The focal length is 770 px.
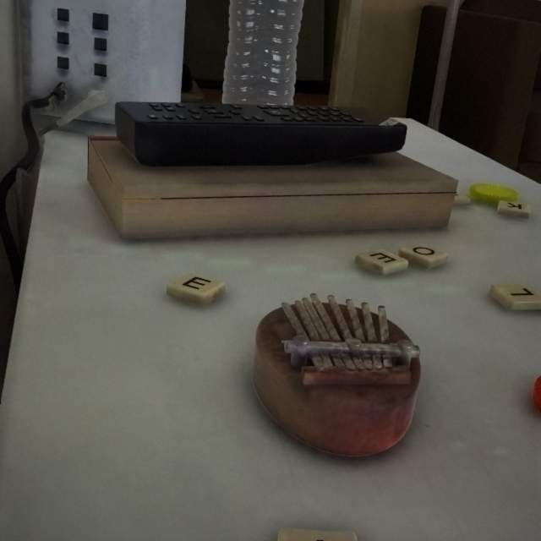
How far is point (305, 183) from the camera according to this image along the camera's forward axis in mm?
400

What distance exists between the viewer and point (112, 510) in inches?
7.70

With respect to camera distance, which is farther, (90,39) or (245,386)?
(90,39)

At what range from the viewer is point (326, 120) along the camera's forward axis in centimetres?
43.4

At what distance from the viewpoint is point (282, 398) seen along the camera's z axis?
0.231 metres

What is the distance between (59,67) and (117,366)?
0.368 meters

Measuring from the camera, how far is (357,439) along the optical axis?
22.2cm

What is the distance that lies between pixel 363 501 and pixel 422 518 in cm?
1.6

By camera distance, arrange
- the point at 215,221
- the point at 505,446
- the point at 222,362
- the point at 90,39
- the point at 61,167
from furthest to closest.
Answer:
the point at 90,39 > the point at 61,167 > the point at 215,221 > the point at 222,362 > the point at 505,446

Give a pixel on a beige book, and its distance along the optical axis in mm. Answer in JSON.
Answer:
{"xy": [197, 199], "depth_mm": 383}

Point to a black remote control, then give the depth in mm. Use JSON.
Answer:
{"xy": [284, 133], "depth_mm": 418}

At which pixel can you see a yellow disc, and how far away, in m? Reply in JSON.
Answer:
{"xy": [486, 189], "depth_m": 0.514}

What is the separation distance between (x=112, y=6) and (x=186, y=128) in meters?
0.196

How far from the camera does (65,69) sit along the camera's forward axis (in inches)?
22.29

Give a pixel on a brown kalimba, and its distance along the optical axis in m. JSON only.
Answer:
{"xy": [370, 397], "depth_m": 0.221}

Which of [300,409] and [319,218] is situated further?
[319,218]

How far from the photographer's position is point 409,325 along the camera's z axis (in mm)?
317

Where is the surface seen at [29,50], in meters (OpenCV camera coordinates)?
(-0.178, -0.162, 0.567)

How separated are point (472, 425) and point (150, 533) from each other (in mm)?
113

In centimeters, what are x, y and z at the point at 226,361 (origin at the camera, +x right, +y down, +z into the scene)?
(-1.5, 3.2, 27.4)

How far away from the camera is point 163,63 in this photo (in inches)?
23.29
